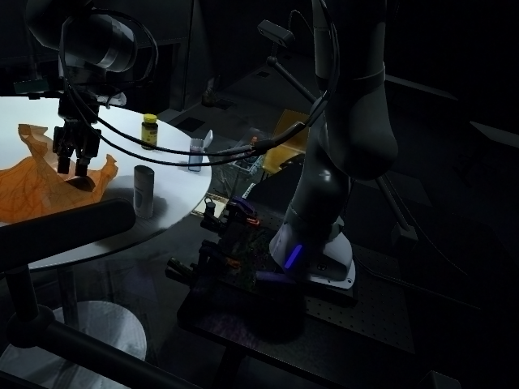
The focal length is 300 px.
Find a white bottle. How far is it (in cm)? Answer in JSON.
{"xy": [139, 196], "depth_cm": 65.4}
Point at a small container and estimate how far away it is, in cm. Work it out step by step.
Location: (201, 144)
Endpoints: (189, 148), (212, 138)
Size in the image = √((212 - 189)² + (148 - 138)²) = 25 px
True size ≈ 7.3 cm
Distance = focal length × true size / size in the image = 300 × 7.3 / 25 = 87.6 cm
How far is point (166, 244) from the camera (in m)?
2.04
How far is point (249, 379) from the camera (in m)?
1.45
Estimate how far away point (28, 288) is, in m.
0.22
